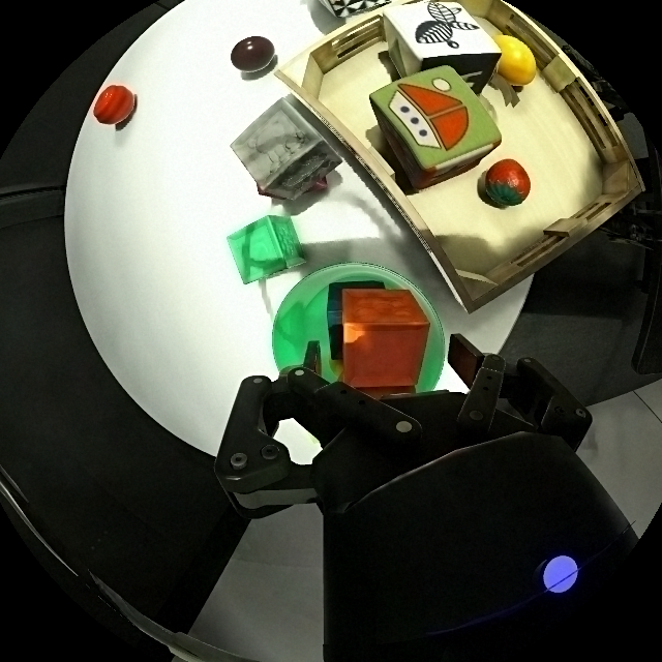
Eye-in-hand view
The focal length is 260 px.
### What's the depth of the small dark red toy at (x=256, y=53) in this frame?
15.3 cm.

### dist the grey block at (x=270, y=146) to the point at (x=202, y=545)?
135.2 cm.

### Is the green block at (x=254, y=252) more distant from the camera than 47 cm? Write 1 for yes and 0 for no.
0

### Estimate how far from the lens the colourful picture block at (x=421, y=125) is.
13.2 cm.

### the depth at the orange block at (x=401, y=332)?
15.9 cm.

### Going by depth from the camera, is the point at (x=196, y=464) the nearer one relative to the grey block at (x=270, y=146)? Write 1 for yes and 0 for no.
0

### camera to the point at (x=508, y=324) distance pls
24.4 cm.

